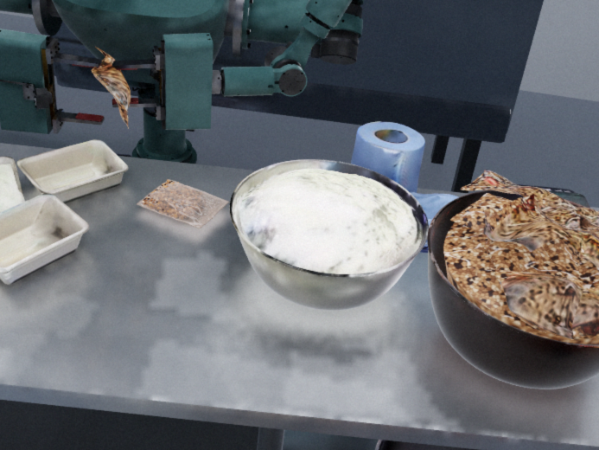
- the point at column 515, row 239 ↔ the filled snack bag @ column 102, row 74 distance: 2.1 ft
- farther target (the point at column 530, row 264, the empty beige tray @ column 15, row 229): the empty beige tray @ column 15, row 229
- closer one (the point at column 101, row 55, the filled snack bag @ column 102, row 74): the filled snack bag @ column 102, row 74
